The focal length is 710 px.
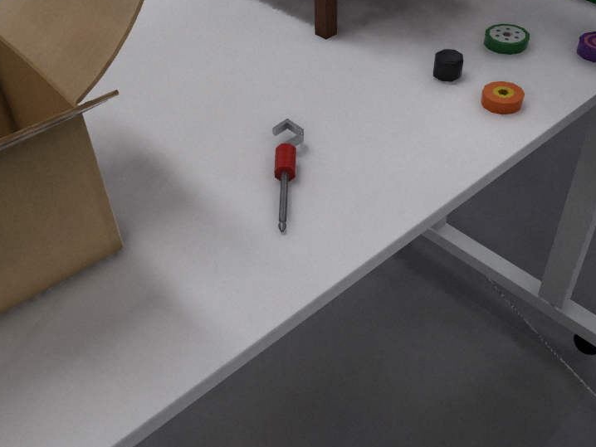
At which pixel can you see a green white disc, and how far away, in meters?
(505, 44), 0.581 meters

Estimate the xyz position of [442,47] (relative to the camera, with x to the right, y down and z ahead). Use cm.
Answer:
(12.2, -14.9, 59.9)

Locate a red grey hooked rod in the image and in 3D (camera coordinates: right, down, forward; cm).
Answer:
(281, 171), at (-1.1, -3.5, 46.8)

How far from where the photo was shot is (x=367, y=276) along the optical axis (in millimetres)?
1481

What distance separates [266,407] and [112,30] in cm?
98.9

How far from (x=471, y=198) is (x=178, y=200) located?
4.191 ft

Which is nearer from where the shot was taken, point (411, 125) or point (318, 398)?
point (411, 125)

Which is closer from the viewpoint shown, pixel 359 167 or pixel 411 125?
pixel 359 167

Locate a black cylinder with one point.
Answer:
(452,66)

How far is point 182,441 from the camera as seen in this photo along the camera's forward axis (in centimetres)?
121.7

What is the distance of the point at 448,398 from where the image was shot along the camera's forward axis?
1263mm

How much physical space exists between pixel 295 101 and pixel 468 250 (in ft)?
3.084

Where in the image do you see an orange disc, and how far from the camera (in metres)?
(510, 99), 0.520 metres

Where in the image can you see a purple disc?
(588, 51)

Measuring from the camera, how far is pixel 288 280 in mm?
410

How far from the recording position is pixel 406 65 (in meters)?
0.579

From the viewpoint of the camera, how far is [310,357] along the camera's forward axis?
1.336 meters

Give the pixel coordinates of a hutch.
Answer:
(328, 6)

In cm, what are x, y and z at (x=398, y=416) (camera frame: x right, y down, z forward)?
(17.6, 34.0, 124.0)

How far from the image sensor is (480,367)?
1308 millimetres

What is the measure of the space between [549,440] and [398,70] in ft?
2.846

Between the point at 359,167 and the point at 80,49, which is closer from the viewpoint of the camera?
the point at 80,49

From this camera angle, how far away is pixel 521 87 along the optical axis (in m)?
0.550
